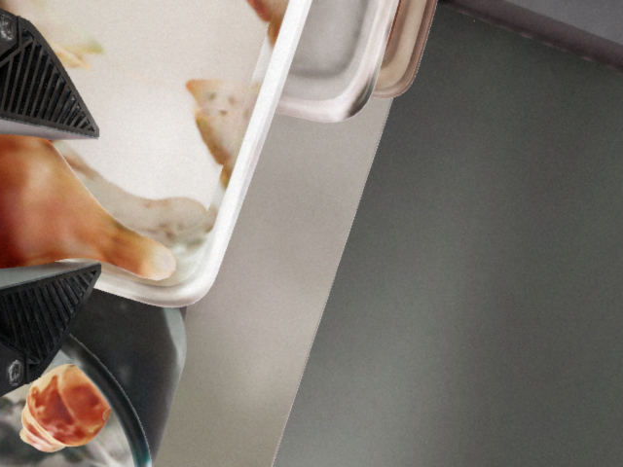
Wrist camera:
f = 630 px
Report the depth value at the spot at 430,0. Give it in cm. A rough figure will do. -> ~34 cm.
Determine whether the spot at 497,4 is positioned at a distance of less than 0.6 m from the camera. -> Nope.
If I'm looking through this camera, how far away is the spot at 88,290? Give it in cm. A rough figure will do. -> ~18 cm.
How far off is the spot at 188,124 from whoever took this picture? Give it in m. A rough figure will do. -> ~0.26 m.
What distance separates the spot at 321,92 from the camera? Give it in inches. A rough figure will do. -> ~11 in.
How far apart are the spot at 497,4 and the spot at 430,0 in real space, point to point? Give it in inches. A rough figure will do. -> ~32 in.
